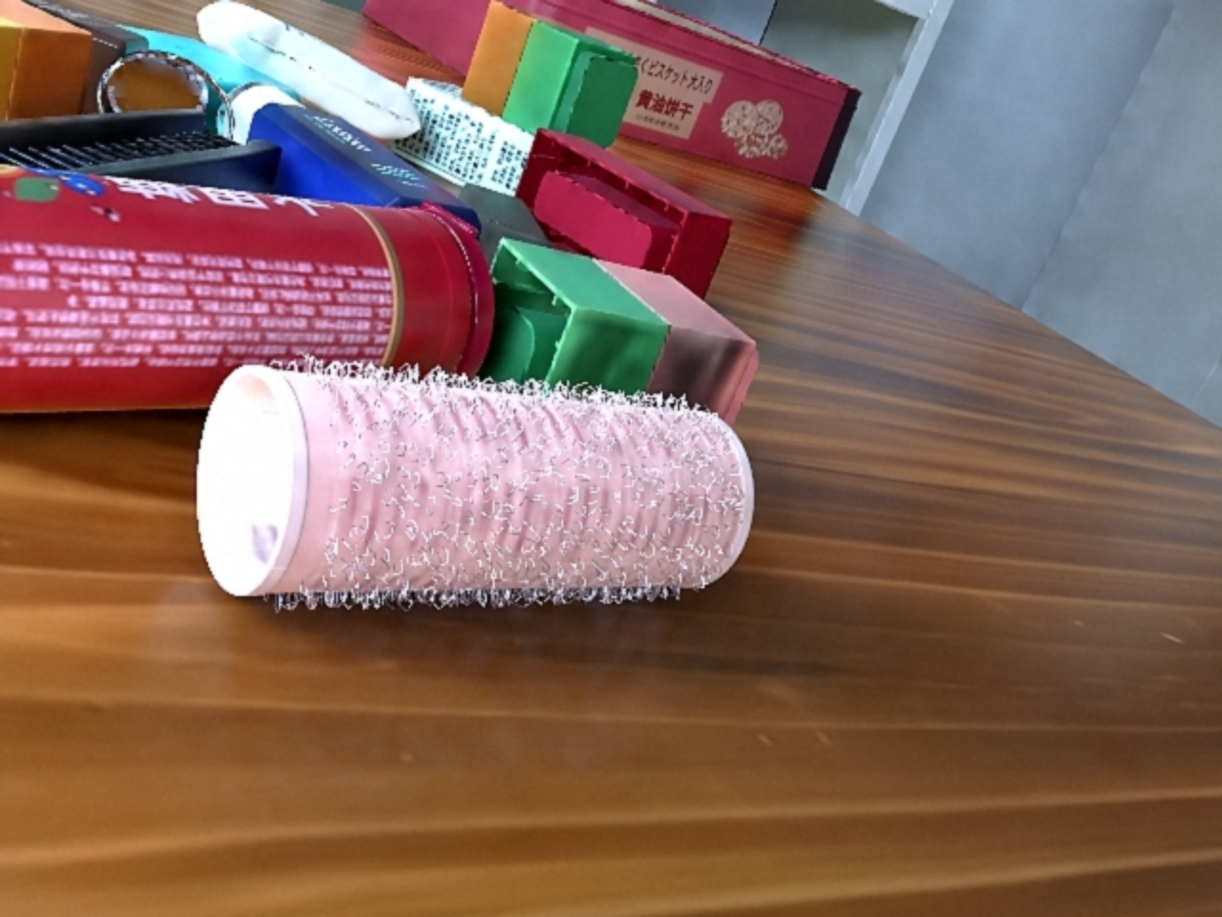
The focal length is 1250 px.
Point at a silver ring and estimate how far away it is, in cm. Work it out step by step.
Position in the image: (170, 86)
Opposite edges: (101, 74), (228, 101)
Apparent size = √((228 − 101)² + (101 − 74)²) = 130 px
Physical size ≈ 3.0 cm
Depth = focal length × physical size / apparent size = 1250 × 3.0 / 130 = 28.8 cm
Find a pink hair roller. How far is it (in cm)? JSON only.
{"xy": [367, 451], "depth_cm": 14.2}
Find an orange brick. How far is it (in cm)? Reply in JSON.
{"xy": [489, 50], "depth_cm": 39.5}
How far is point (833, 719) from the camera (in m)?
0.18
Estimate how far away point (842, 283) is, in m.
0.50
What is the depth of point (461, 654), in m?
0.16
